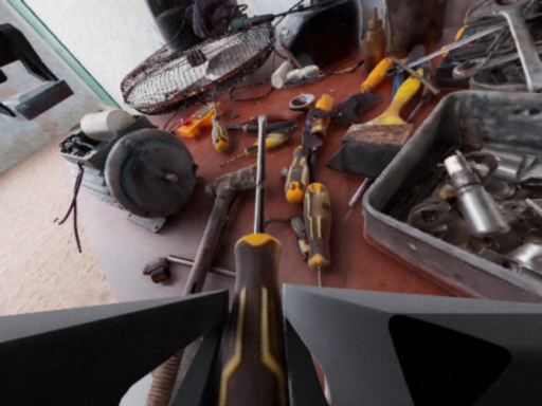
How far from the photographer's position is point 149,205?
249 millimetres

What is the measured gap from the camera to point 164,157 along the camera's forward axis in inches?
9.90

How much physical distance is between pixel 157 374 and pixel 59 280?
5.884ft

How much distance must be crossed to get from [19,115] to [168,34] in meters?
0.37

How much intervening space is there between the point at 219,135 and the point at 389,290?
0.32 metres

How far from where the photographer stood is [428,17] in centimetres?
34.8

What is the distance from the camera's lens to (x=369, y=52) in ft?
1.18

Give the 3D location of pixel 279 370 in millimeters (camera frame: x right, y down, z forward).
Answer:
(3, 49, 61)

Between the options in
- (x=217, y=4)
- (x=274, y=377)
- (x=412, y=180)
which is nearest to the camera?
(x=274, y=377)

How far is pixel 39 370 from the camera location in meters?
0.02

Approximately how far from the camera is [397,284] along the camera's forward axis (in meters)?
0.17

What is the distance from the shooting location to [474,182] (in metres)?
0.15

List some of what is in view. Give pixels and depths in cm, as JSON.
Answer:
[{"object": "small brown bottle", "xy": [374, 54], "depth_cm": 35.9}, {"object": "hammer", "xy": [222, 184], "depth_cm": 26.8}, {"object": "electric motor", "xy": [159, 161], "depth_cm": 24.7}, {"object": "wire cage fan", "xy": [178, 41], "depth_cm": 50.7}, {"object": "long screwdriver", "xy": [265, 358], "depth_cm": 6.2}, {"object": "paint brush", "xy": [377, 147], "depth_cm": 24.2}]

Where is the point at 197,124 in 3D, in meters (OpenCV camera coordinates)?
(-0.150, -0.160, 0.425)

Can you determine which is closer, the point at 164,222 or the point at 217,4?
the point at 164,222

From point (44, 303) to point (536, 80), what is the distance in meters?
2.05

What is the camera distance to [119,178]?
8.72 inches
